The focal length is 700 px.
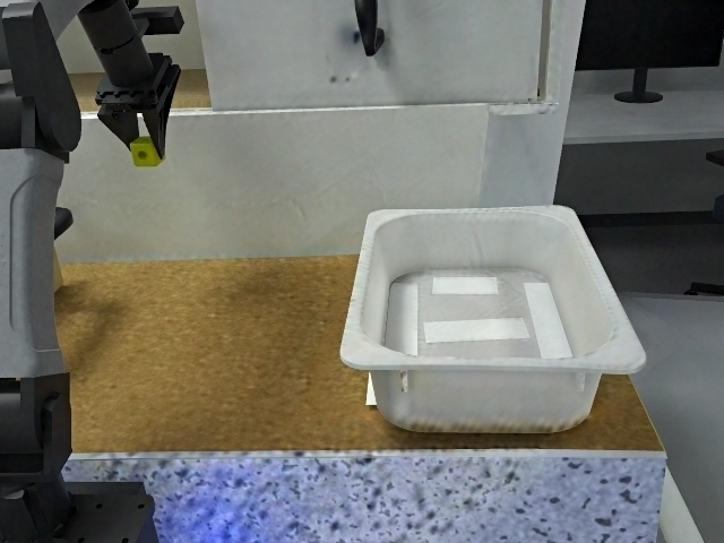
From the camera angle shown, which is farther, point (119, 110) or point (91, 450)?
point (119, 110)

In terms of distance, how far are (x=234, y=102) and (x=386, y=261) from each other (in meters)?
0.333

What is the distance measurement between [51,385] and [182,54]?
36.31 inches

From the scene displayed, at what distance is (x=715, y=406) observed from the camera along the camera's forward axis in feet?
3.444

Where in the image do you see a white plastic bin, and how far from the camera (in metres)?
(518,359), 0.674 metres

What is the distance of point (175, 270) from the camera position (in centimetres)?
113.5

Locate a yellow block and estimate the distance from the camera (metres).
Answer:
(140, 148), 0.922 metres

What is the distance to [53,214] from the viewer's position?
0.642 m

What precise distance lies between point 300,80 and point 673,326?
779mm

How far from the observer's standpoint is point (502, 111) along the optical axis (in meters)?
1.034

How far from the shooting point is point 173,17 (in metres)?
0.908

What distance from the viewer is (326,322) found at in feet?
3.142

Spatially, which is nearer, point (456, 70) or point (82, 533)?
point (82, 533)

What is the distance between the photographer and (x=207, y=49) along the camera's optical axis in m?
1.029

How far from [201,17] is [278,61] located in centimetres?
12.4

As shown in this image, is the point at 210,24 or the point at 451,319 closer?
the point at 451,319

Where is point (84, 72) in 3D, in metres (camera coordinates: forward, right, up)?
(1.394, -0.549, 0.393)

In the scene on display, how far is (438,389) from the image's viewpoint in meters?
0.705

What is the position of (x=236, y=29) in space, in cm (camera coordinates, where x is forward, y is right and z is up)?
(101.4, -18.0, 34.8)
